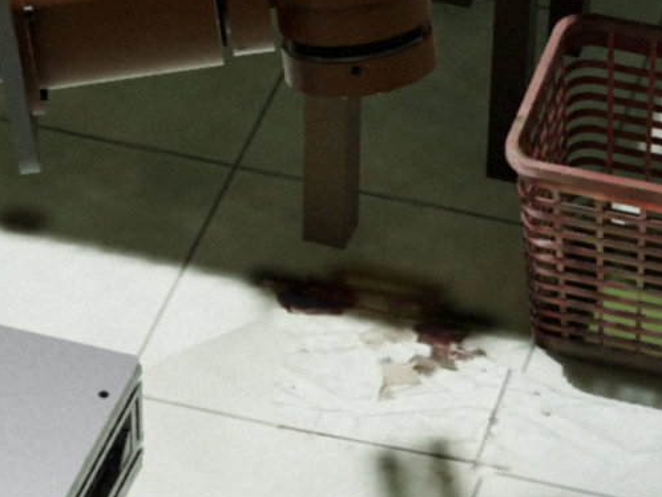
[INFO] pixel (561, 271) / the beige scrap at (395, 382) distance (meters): 0.22
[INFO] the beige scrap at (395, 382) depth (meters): 4.21
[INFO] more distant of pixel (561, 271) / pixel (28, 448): pixel (561, 271)
